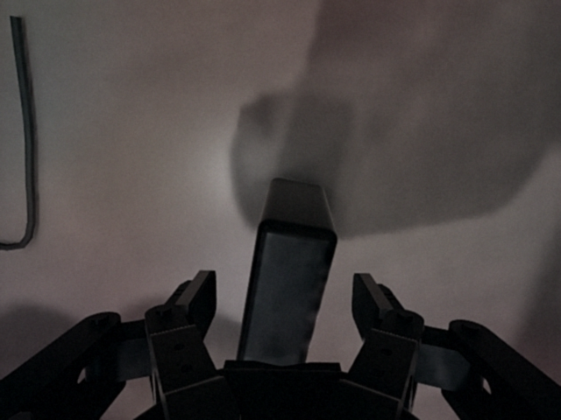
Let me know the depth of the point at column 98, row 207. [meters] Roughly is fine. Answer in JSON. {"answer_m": 0.25}
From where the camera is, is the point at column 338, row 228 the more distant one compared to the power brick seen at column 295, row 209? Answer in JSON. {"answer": true}
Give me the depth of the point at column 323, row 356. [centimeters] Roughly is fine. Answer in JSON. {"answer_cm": 29}
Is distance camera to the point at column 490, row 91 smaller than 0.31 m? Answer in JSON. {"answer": true}
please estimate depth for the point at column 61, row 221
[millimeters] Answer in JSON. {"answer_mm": 256}
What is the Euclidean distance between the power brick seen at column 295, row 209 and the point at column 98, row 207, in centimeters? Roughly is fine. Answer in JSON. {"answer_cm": 17}
